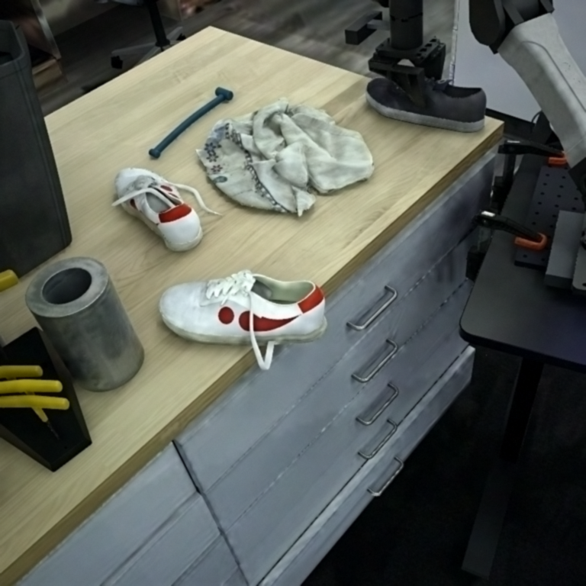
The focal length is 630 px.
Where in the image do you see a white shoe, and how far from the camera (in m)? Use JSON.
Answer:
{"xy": [226, 320], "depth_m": 0.843}

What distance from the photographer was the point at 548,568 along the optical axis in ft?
4.746

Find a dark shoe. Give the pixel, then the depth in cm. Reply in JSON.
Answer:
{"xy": [468, 110], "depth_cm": 110.3}

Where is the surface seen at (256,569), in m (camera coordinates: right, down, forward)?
(-0.069, 0.529, 1.210)

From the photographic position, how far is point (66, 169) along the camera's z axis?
1.209m

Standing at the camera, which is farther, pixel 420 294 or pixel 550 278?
pixel 420 294

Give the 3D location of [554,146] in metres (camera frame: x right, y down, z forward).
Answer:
(0.454, -0.254, 1.098)

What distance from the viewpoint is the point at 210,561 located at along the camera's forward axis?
1.037m

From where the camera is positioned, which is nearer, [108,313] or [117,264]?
[108,313]

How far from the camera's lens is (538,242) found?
0.930 m

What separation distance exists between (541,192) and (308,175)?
380mm

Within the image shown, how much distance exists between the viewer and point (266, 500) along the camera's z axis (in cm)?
109.2

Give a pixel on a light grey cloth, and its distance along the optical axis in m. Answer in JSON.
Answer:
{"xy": [310, 159], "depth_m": 1.098}

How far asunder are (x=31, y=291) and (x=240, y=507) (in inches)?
19.74

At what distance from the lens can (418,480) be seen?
1627 mm

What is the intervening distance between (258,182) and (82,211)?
1.047ft

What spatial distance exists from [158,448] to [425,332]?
26.75 inches

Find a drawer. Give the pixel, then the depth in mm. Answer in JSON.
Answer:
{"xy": [268, 466], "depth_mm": 1040}

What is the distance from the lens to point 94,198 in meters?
1.133

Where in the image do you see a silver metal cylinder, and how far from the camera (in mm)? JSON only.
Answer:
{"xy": [71, 294], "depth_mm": 807}

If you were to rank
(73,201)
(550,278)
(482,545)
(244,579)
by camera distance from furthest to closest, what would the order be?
(482,545) → (244,579) → (73,201) → (550,278)

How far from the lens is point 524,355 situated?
2.746 feet
